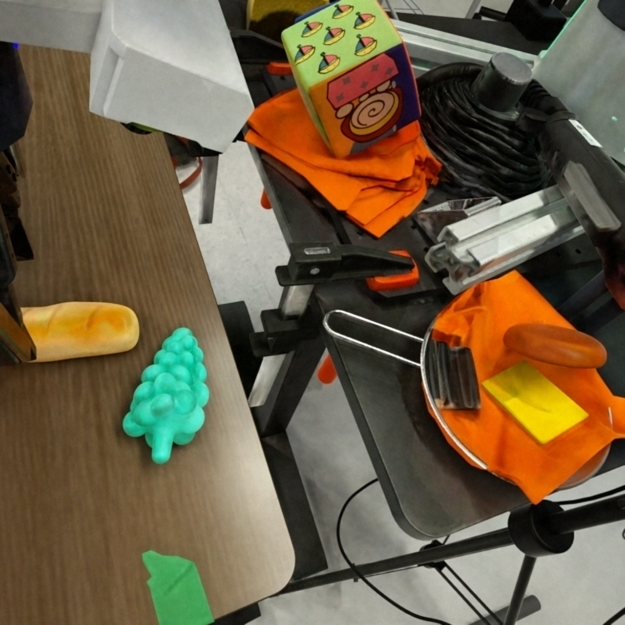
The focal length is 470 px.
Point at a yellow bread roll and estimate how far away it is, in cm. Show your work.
Location: (91, 325)
Edges: (77, 301), (84, 356)
Apparent span = sqrt((84 - 77)^2 + (356 - 301)^2) = 55 px
True span: about 3.3 cm
Distance = focal length * true span / apparent span = 470 * 3.3 / 55 = 28.2 cm
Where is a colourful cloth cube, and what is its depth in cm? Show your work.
Location: (359, 37)
Edges: (301, 96), (406, 50)
Apparent span = sqrt((406 - 301)^2 + (96 - 50)^2) = 115 px
True span: about 8.3 cm
Distance = focal length * true span / apparent span = 470 * 8.3 / 115 = 33.9 cm
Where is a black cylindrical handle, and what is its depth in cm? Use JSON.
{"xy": [569, 157], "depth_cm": 37.7}
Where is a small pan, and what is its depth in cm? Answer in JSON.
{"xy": [424, 363], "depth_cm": 30.7}
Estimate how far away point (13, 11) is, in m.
0.122
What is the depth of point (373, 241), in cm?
37.4
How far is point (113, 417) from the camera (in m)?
0.272
